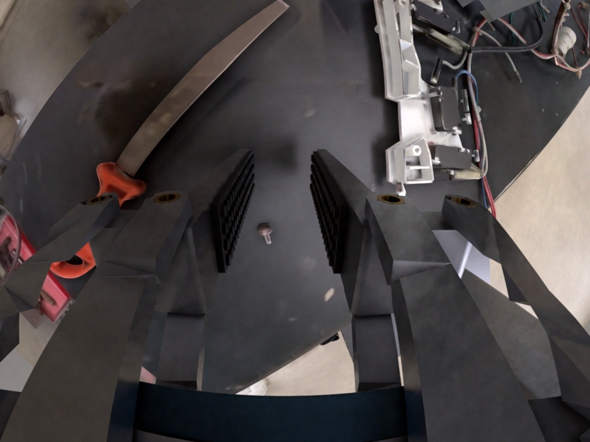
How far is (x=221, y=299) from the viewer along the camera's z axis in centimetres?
18.6

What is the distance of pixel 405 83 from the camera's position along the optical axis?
0.14 metres

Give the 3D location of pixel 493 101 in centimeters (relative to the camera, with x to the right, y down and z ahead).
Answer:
(15.7, -9.5, 16.8)

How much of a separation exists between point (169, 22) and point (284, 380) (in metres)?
1.39

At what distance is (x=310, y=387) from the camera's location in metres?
1.22

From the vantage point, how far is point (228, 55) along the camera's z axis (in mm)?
137

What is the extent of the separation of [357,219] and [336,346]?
1.25 meters

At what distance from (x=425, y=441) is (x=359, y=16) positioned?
203 mm

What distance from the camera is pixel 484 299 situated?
0.47 meters

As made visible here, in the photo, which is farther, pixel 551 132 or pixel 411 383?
pixel 551 132

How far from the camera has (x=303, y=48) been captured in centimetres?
14.9

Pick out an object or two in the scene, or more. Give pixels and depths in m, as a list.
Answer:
- door switch assembly (430, 144): 0.155 m

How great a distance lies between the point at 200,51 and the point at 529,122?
0.884 ft

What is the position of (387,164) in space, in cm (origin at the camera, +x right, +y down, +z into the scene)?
(5.5, -3.4, 15.7)

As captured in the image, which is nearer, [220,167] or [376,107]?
[220,167]

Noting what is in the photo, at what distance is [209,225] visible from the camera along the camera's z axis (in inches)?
2.53

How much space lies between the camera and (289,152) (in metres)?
0.17

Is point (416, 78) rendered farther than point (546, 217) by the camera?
No
